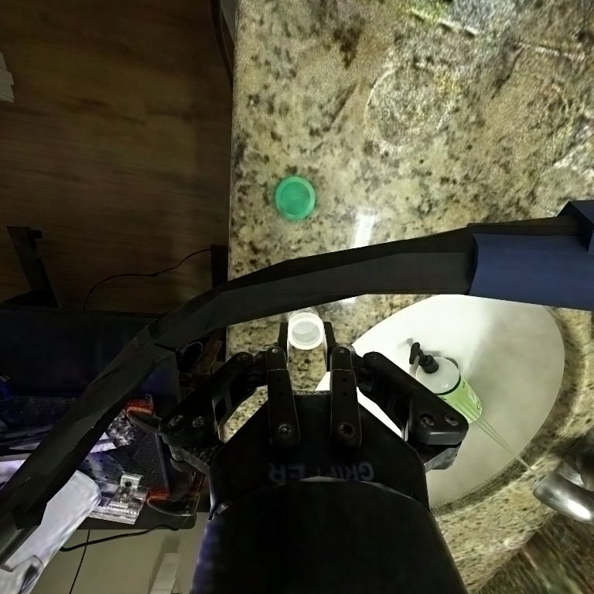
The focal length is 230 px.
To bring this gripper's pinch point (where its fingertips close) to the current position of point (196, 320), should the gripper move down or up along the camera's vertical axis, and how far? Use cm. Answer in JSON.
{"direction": "up", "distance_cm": 2.6}

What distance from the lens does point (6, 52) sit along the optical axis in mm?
763

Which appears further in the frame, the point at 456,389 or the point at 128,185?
the point at 128,185

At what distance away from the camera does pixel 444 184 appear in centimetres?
18.4

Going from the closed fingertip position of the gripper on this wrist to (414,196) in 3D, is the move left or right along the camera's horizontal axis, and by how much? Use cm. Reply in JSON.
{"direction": "right", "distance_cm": 9.0}

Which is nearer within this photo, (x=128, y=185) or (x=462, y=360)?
(x=462, y=360)

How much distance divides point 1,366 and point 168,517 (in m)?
0.489

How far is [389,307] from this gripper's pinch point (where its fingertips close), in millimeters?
93

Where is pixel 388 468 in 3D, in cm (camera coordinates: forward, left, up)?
(8.4, -3.4, -6.3)

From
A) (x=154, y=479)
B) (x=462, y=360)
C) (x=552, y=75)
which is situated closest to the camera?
(x=552, y=75)

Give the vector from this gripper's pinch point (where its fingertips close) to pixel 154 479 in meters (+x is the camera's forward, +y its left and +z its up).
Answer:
(0.284, 0.304, -0.350)

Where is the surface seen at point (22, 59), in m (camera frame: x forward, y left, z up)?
(0.770, 0.928, 0.803)

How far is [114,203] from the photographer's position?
0.946 metres

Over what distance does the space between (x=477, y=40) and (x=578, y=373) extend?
14.05 inches

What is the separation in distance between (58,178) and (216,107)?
0.691 metres

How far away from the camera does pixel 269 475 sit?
8.2cm

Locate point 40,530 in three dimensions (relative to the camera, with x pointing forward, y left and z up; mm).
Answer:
(321, 361, -328)

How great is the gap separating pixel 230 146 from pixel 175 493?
1093 mm

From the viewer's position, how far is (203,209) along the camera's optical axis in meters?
0.967

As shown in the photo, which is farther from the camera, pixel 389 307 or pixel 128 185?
pixel 128 185

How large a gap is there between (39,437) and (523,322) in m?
0.783

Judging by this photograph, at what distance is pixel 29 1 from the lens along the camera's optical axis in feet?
2.362

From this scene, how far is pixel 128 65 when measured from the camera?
0.785 m

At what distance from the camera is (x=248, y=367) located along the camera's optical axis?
13.4cm

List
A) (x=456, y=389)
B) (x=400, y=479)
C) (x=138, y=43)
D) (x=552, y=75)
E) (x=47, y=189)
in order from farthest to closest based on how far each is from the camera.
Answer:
(x=47, y=189)
(x=138, y=43)
(x=456, y=389)
(x=552, y=75)
(x=400, y=479)

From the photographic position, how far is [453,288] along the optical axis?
0.021 m

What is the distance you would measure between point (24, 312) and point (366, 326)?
0.487m
